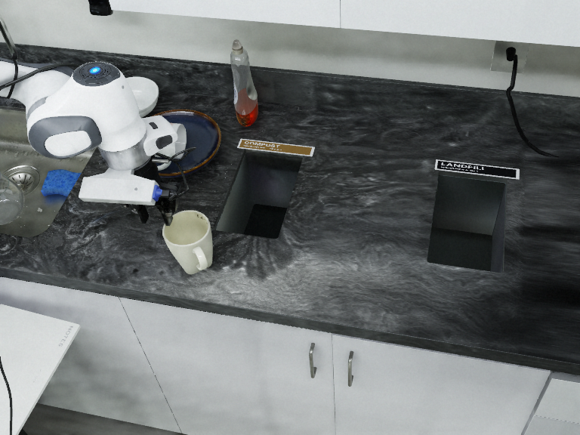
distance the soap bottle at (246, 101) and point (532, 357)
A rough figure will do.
~0.8 meters

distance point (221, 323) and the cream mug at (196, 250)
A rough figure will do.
~0.2 meters

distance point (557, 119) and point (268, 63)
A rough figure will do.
~0.7 meters

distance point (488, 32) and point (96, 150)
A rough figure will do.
~1.0 meters

